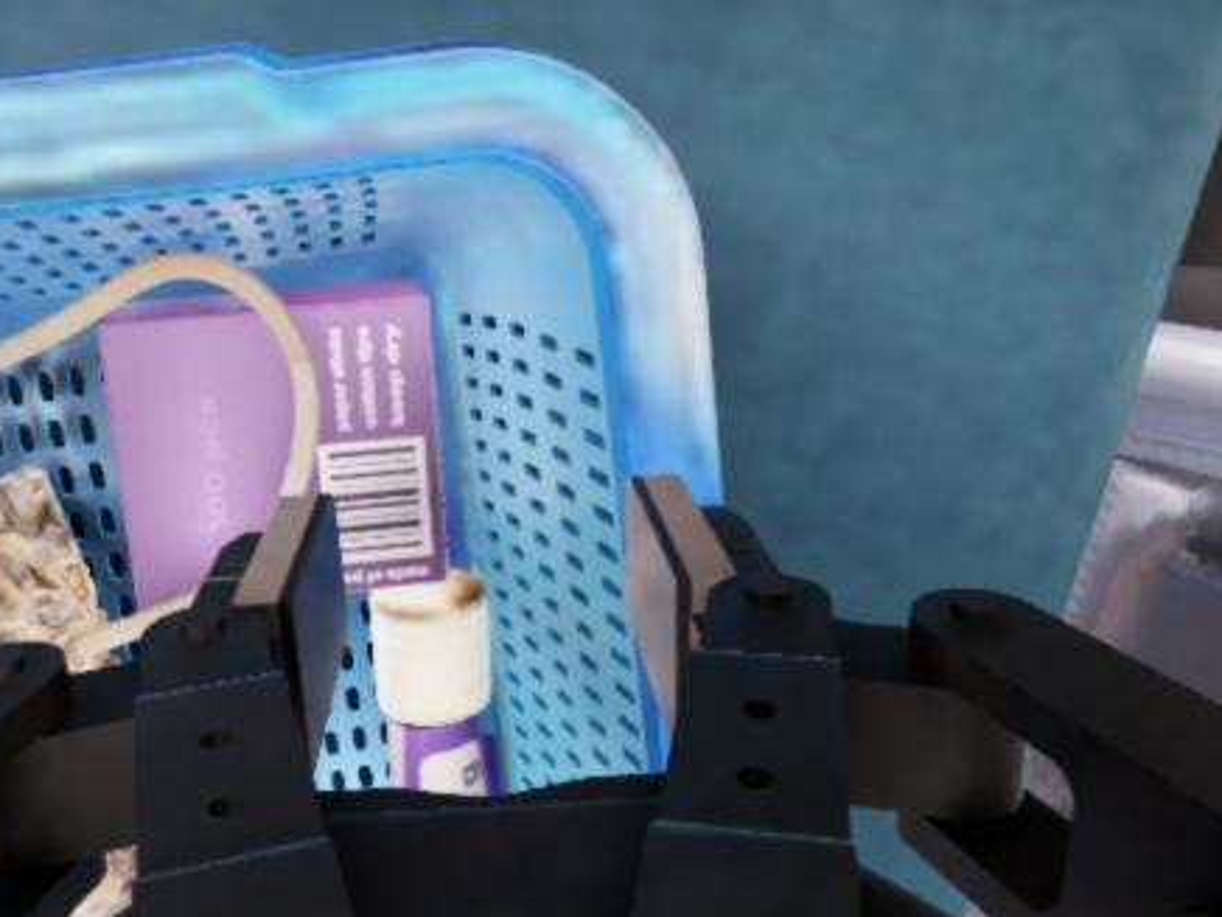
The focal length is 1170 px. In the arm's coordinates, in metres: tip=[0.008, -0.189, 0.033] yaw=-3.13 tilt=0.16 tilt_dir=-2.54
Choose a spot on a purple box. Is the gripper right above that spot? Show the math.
Purple box: at (231, 424)
Where the gripper would land: (415, 422)
Offset right in the picture ≈ -0.039 m
Offset up in the picture ≈ 0.003 m
Picture right, in the arm's axes = (cos(yaw), sin(yaw)) = (cos(-3.13), sin(-3.13)) = (-1.000, -0.012)
Picture up, in the arm's axes = (-sin(yaw), cos(yaw)) = (0.012, -1.000)
Move = offset right × picture right + offset up × picture up = -0.039 × (-1.000, -0.012) + 0.003 × (0.012, -1.000) = (0.039, -0.003) m
New position = tip + move = (0.008, -0.189) + (0.039, -0.003) = (0.047, -0.192) m
Distance to move = √(0.039² + (-0.003)²) = 0.039 m
Lined up (within 0.02 m)? 0.039 ≥ 0.02, so no
